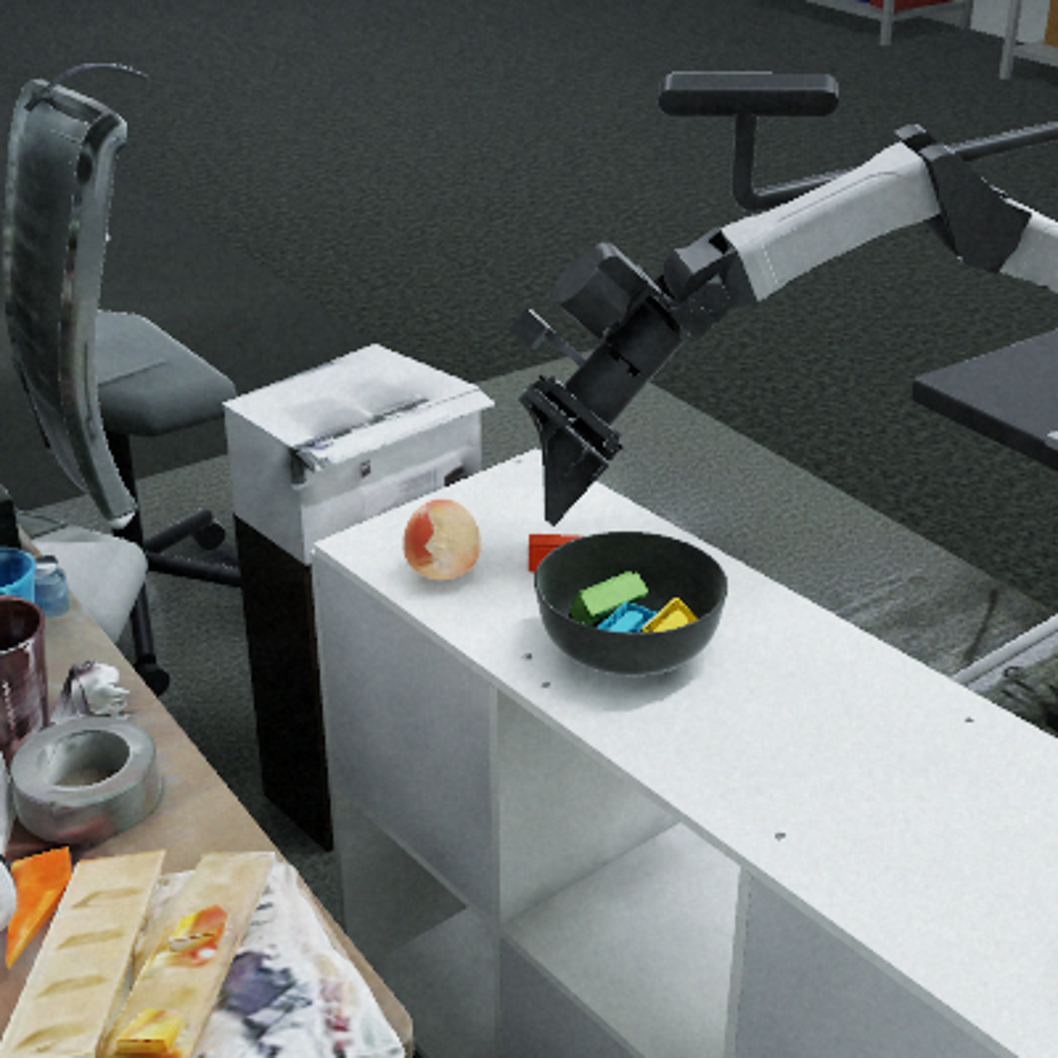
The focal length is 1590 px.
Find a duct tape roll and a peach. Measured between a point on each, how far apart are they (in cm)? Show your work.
Duct tape roll: at (62, 823), depth ≈ 127.3 cm
Peach: at (429, 532), depth ≈ 145.4 cm
Gap across the image ≈ 36.7 cm
Depth gap = 145.4 - 127.3 = 18.1 cm
Straight-line distance = √(gap across the image² + depth gap²) = √(36.7² + 18.1²) = 40.9 cm
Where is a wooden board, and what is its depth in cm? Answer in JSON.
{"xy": [210, 895], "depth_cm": 119.8}
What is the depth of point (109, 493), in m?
1.996
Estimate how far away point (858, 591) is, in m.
2.792
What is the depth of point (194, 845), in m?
1.284
